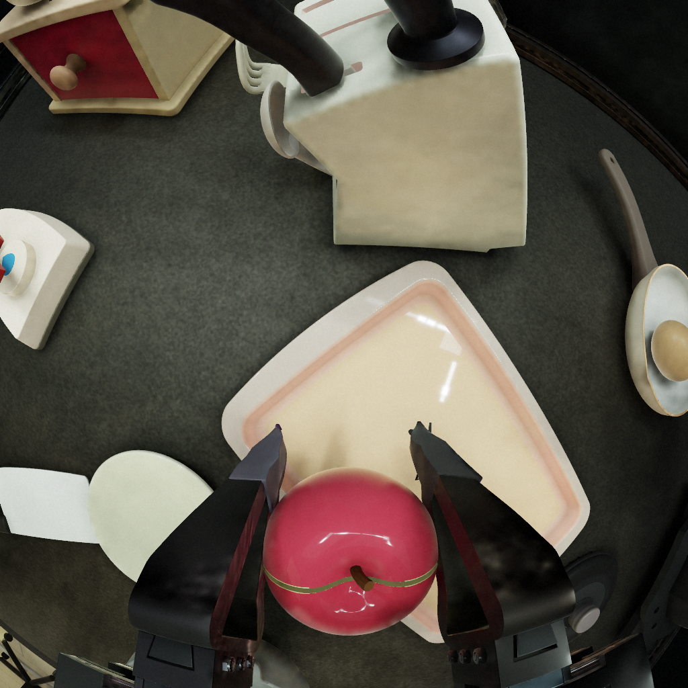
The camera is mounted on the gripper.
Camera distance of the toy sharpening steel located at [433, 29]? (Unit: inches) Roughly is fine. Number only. 2
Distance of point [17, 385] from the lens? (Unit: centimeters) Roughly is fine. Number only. 16
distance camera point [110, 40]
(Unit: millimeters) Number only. 107
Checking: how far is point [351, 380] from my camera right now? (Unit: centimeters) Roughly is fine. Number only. 18
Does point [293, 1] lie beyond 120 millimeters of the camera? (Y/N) Y
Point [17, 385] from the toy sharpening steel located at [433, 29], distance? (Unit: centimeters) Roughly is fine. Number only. 29
